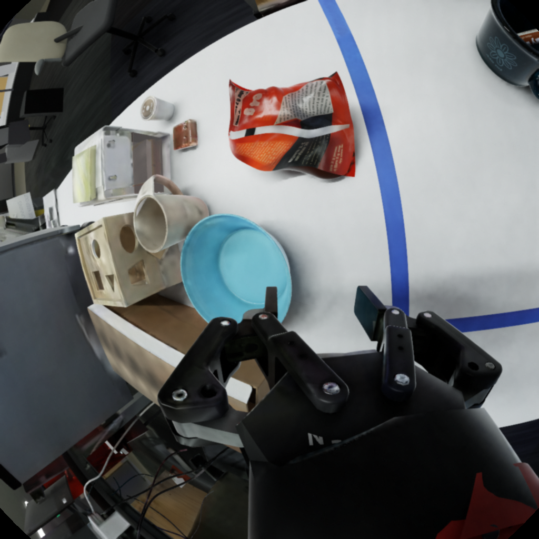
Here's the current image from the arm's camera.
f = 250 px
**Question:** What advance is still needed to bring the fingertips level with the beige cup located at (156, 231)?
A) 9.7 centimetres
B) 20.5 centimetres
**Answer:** B)

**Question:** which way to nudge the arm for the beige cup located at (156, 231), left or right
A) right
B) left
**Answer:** B)

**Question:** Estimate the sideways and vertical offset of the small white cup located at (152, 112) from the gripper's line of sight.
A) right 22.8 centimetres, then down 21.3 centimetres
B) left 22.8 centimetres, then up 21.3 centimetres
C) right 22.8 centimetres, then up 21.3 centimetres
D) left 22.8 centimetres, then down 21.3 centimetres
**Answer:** B)

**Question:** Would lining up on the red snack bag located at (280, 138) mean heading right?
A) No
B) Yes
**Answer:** A)

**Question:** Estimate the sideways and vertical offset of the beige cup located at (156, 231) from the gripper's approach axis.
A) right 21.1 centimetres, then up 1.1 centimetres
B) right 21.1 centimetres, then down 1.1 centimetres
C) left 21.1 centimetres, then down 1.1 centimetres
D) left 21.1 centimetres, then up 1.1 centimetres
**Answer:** D)

